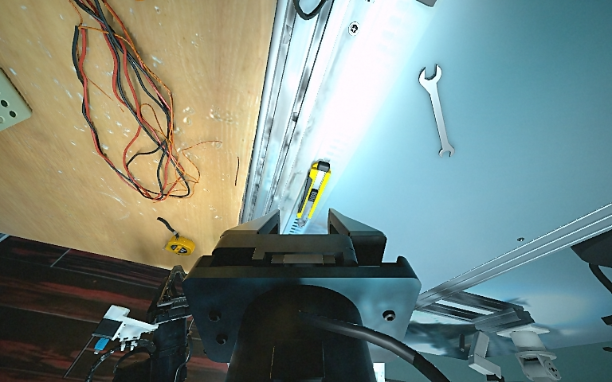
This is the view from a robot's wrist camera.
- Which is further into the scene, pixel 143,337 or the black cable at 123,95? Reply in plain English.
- Checking pixel 143,337 against the black cable at 123,95, the farther from the camera turns out to be pixel 143,337.
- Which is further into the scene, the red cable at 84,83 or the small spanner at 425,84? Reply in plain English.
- Checking the red cable at 84,83 against the small spanner at 425,84, the farther from the camera turns out to be the red cable.
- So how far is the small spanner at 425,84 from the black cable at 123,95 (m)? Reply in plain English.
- The vector from the small spanner at 425,84 to the black cable at 123,95 has a length of 0.361m.
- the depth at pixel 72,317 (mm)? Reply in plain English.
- The distance from the camera to pixel 72,317 is 565mm.
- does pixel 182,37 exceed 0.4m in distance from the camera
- No
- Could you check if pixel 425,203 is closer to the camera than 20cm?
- No
